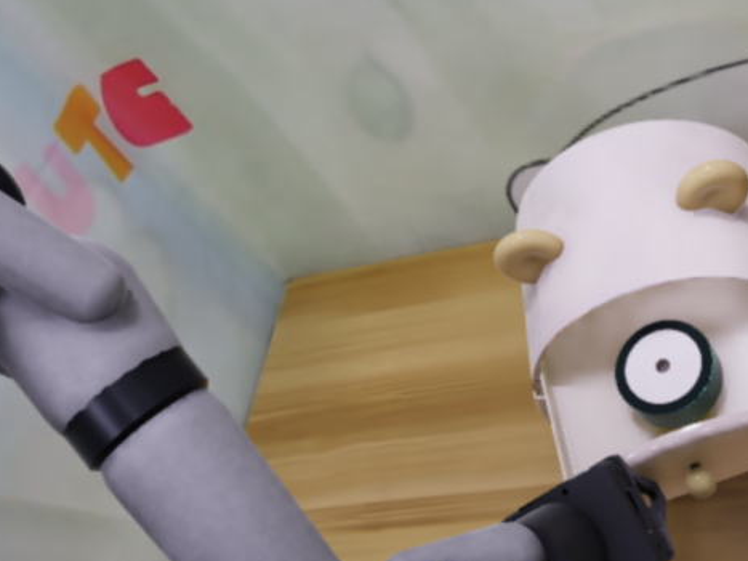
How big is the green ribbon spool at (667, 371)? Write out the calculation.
Actual size ≈ 7.6 cm
Opposite edges: (631, 335), (707, 411)
Apparent size = √((707 - 631)² + (411 - 335)²) = 107 px
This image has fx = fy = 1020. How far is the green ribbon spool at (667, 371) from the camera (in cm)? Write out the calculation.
Depth = focal length × actual size / apparent size = 1020 × 7.6 / 107 = 72.4 cm
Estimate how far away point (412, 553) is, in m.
0.519
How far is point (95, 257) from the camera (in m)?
0.454
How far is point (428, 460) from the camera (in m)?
0.986
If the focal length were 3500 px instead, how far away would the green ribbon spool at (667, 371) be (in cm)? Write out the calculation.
Depth = focal length × actual size / apparent size = 3500 × 7.6 / 107 = 248.6 cm
